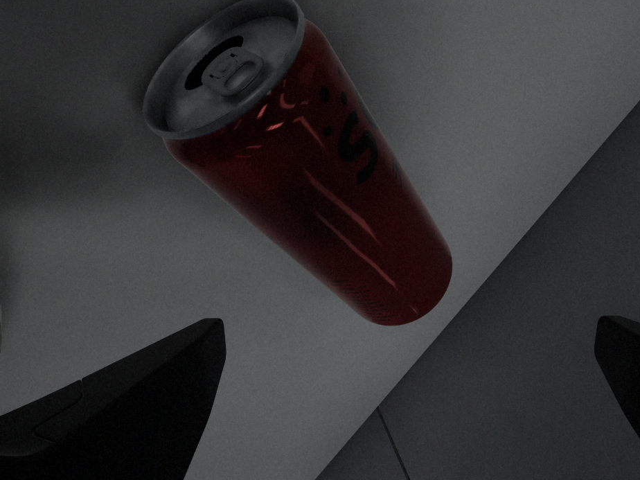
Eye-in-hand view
* **the red drink can at pixel column 266, row 100 breadth (inches):** 2.1
* **real length of the red drink can at pixel column 266, row 100 (inches):** 5.7
